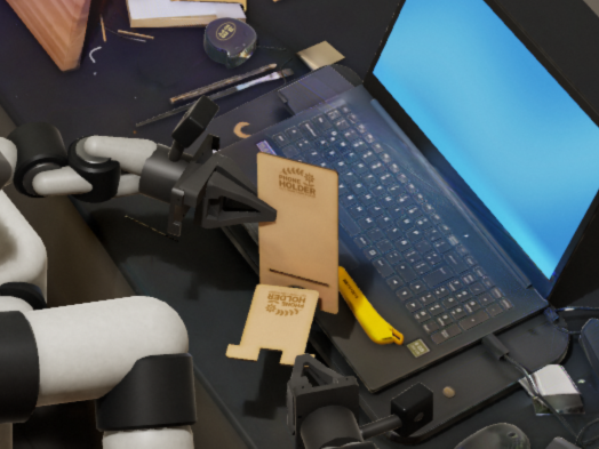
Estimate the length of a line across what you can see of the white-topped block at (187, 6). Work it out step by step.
Actual span ≈ 13.6 cm
Edge pixels: (127, 6), (239, 6)
Span in pixels = 239 − 127 = 112 px
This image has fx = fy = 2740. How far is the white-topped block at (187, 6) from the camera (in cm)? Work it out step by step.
Distance from the camera = focal length × actual span / span in pixels = 2740 × 13.6 / 112 = 332.7 cm
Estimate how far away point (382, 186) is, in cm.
312.1
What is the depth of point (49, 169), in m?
2.878
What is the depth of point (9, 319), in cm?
233.3
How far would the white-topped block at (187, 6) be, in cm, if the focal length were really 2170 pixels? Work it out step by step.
Distance from the camera = focal length × actual span / span in pixels = 2170 × 13.6 / 112 = 263.5 cm
